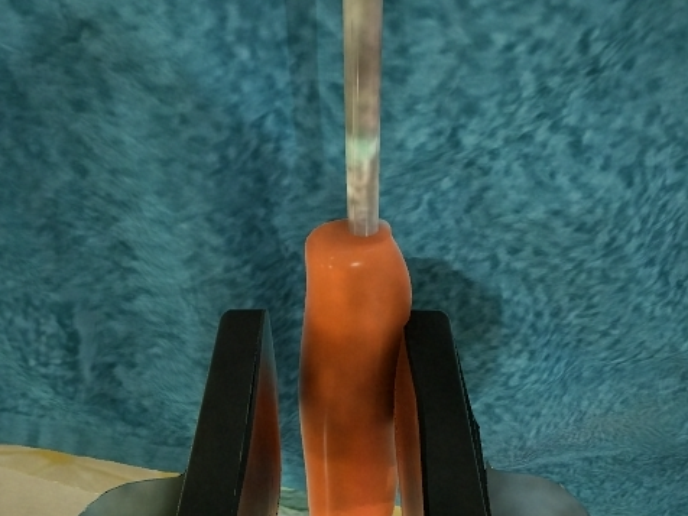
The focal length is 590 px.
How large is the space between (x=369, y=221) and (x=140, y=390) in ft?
0.28

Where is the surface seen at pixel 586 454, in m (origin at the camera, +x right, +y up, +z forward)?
(0.063, -0.052, 0.152)

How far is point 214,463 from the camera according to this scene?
6.5 centimetres

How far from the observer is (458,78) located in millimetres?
82

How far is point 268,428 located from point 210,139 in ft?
0.14

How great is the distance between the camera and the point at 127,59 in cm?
8.3

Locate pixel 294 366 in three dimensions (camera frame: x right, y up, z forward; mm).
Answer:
(-11, -23, 126)

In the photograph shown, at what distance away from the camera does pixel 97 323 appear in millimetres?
119

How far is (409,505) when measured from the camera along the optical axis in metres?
0.07

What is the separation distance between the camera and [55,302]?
4.46 inches

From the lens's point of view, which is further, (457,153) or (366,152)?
(457,153)

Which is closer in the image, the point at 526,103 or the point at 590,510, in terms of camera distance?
the point at 526,103

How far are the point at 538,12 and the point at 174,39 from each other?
1.85 inches

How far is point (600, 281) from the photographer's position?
0.358 ft

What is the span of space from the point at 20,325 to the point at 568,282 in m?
0.11

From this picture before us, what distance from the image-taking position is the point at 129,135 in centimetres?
9.0

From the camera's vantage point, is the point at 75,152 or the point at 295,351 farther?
the point at 295,351
